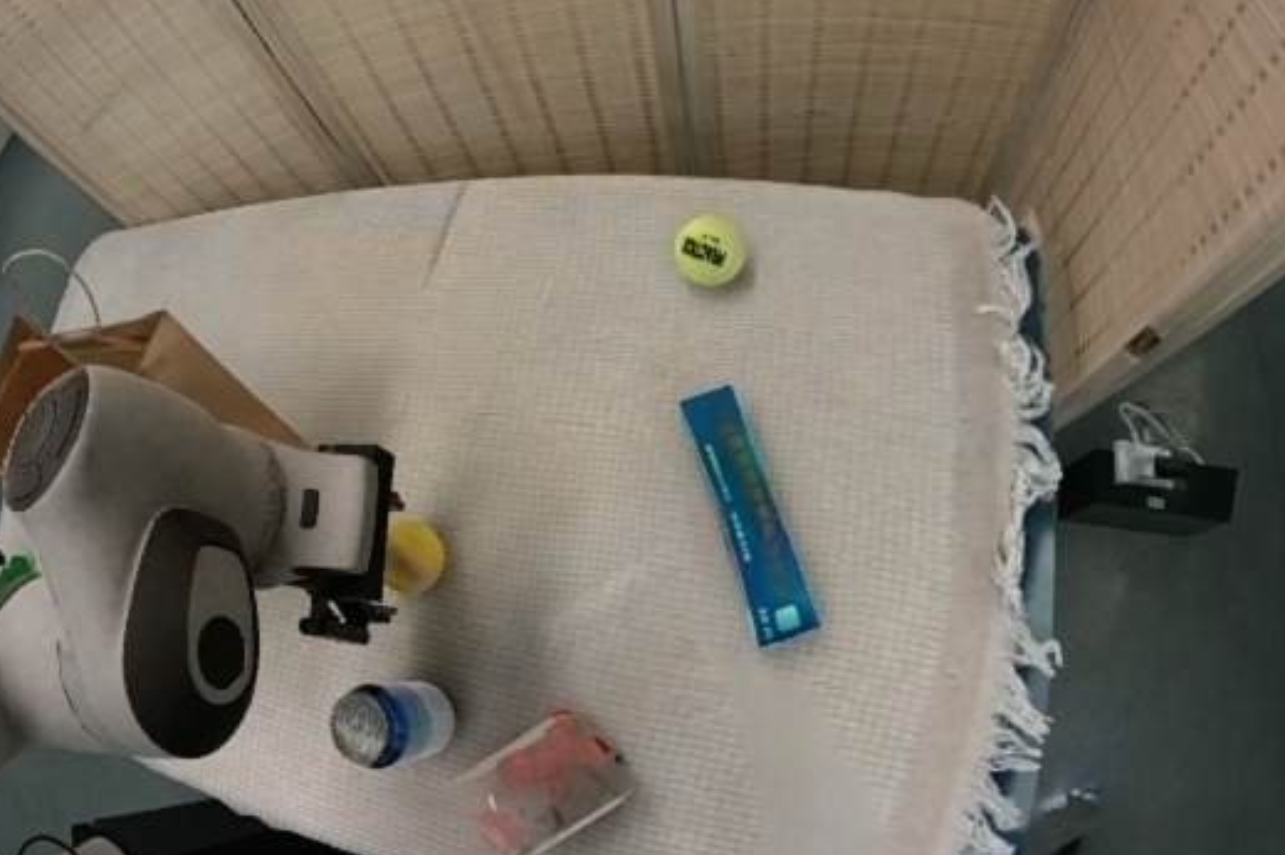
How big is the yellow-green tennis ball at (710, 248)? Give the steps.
Real size ≈ 6.3 cm
Endpoints: (684, 275), (733, 226)
Apparent size = √((733 − 684)² + (275 − 226)²) = 69 px
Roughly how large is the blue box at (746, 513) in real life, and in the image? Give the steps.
Real size ≈ 20.5 cm
Endpoints: (706, 392), (788, 639)
Apparent size = √((788 − 706)² + (639 − 392)²) = 260 px
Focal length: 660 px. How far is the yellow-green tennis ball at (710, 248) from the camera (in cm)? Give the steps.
Distance = focal length × real size ÷ apparent size = 660 × 6.3 ÷ 69 = 60.3 cm
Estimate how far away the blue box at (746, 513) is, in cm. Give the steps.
Distance = focal length × real size ÷ apparent size = 660 × 20.5 ÷ 260 = 52.0 cm
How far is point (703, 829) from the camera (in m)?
0.500
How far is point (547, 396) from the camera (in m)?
0.600
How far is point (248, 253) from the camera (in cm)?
68.0
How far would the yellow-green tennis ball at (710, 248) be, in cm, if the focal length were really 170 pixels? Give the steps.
Distance = focal length × real size ÷ apparent size = 170 × 6.3 ÷ 69 = 15.5 cm
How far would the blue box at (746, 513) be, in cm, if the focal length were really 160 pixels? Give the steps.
Distance = focal length × real size ÷ apparent size = 160 × 20.5 ÷ 260 = 12.6 cm
